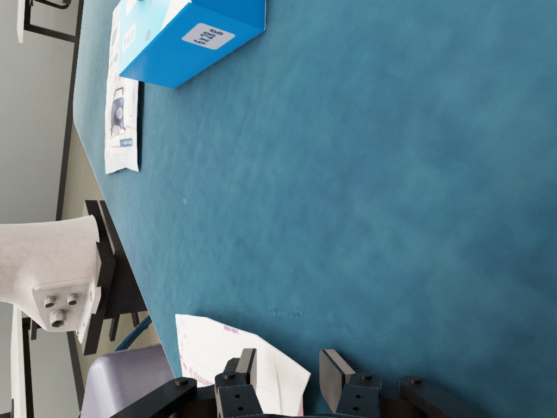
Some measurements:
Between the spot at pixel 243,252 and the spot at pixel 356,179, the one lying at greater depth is the spot at pixel 243,252.
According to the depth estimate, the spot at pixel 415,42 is 6.5 inches from the camera.
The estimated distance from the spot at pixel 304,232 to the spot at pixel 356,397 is 4.2 inches.
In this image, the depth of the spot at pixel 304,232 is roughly 8.7 inches.
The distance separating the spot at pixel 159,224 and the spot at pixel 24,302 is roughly 12.2 inches.
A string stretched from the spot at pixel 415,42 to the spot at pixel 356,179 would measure 2.6 inches.
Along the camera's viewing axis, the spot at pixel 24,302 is 22.1 inches out.
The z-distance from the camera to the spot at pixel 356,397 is 5.0 inches.
